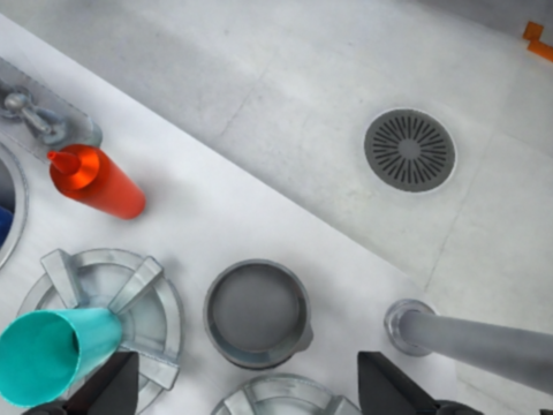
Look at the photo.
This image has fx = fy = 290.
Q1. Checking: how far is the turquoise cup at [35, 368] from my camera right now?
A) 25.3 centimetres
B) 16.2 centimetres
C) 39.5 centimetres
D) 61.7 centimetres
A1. B

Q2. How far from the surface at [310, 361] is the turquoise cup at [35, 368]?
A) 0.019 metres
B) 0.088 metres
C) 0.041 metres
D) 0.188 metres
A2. D

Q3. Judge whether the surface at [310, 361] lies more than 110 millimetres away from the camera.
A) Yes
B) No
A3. A

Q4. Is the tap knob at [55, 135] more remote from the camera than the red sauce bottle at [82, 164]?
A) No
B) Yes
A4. B

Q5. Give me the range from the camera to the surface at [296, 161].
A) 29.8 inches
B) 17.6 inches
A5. A

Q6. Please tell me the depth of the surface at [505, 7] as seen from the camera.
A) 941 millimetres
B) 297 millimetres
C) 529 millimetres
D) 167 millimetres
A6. A

